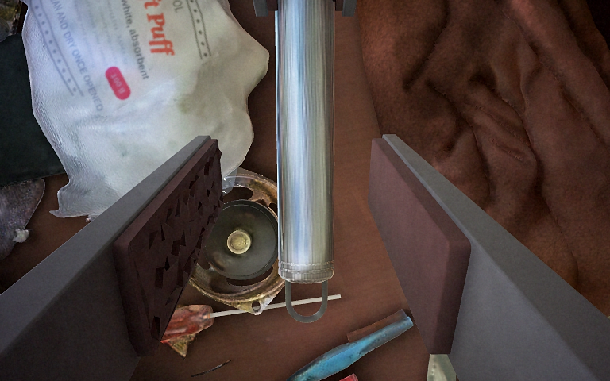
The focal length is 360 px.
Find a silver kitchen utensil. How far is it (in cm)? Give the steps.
Position in the image: (303, 250)
Opposite edges: (277, 161), (334, 161)
Apparent size = 334 - 277 = 57 px
True size ~ 1.7 cm
Depth = focal length * true size / apparent size = 360 * 1.7 / 57 = 10.7 cm
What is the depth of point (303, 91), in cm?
10.3
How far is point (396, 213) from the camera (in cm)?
7.1
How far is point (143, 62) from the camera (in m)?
0.195
